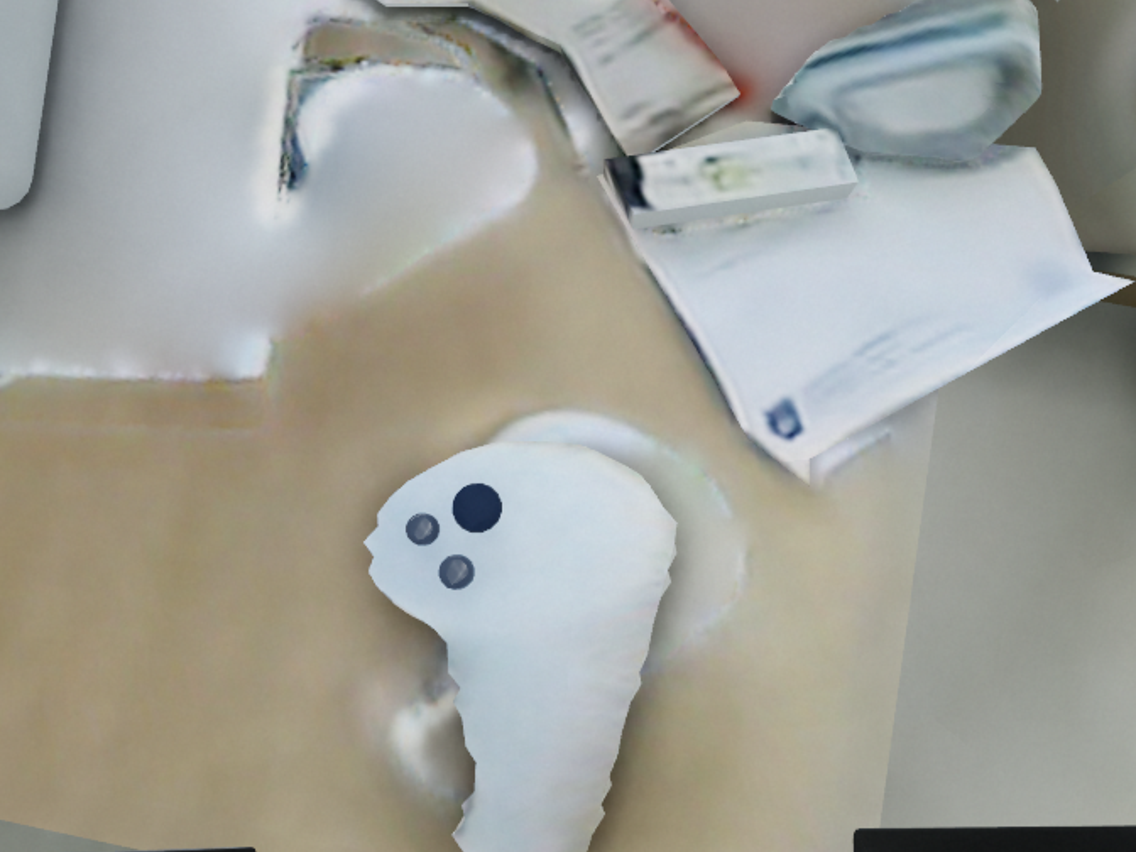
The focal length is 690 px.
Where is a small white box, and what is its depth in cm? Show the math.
Position in the image: (688, 186)
Endpoints: (613, 194), (850, 161)
Apparent span = √((850 - 613)² + (194 - 161)²) = 239 px
Real span ≈ 8.1 cm
Distance from the camera = focal length × real span / apparent span = 690 × 8.1 / 239 = 23.4 cm
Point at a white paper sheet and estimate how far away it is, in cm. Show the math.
Position in the image: (952, 301)
Endpoints: (690, 339), (998, 145)
Apparent span = √((998 - 690)² + (339 - 145)²) = 364 px
Real span ≈ 13.2 cm
Distance from the camera = focal length × real span / apparent span = 690 × 13.2 / 364 = 25.0 cm
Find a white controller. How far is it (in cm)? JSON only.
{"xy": [511, 599], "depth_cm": 20.6}
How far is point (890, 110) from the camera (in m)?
0.24
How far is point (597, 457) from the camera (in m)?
0.22
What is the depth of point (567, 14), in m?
0.25
